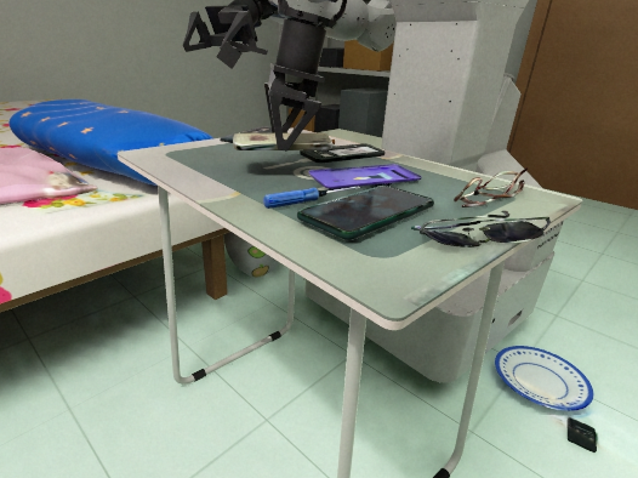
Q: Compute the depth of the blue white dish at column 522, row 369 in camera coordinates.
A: approx. 1.036 metres
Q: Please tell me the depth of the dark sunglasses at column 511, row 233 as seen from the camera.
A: approx. 0.428 metres
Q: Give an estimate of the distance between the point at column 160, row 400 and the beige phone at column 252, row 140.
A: approx. 0.648 metres
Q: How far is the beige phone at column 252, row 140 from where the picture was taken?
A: approx. 0.563 metres
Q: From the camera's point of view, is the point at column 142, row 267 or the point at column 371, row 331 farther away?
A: the point at column 142, row 267
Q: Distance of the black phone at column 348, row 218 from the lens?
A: approx. 0.420 metres
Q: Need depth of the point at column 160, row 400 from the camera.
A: approx. 0.868 metres
